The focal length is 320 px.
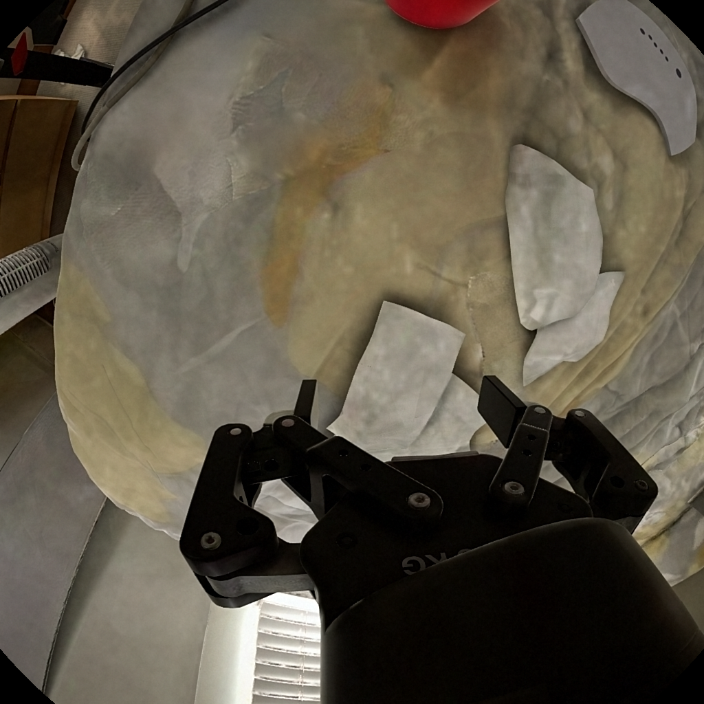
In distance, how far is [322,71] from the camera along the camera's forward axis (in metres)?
0.134

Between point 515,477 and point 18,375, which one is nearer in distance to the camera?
point 515,477

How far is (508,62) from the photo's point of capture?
109 mm

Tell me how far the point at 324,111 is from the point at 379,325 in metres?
0.142

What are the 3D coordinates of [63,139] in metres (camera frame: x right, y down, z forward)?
(-0.962, -0.710, 0.565)

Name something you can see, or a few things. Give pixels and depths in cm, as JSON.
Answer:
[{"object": "white napkin", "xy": [555, 300], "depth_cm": 18.2}]

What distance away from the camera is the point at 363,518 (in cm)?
7.2

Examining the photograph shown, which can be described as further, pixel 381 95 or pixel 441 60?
pixel 381 95

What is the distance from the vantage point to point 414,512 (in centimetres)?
6.5

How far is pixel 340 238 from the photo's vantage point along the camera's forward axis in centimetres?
19.3

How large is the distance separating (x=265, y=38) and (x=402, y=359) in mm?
231

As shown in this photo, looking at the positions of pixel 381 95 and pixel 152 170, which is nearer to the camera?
pixel 381 95

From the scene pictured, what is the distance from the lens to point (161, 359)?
0.735 feet

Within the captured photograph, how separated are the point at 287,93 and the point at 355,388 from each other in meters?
0.201

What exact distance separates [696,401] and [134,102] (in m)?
0.743

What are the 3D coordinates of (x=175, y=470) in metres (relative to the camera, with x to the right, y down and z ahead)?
(-0.195, 0.131, 0.297)

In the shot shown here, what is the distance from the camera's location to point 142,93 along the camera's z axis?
5.19 inches

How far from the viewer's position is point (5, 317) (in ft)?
1.083
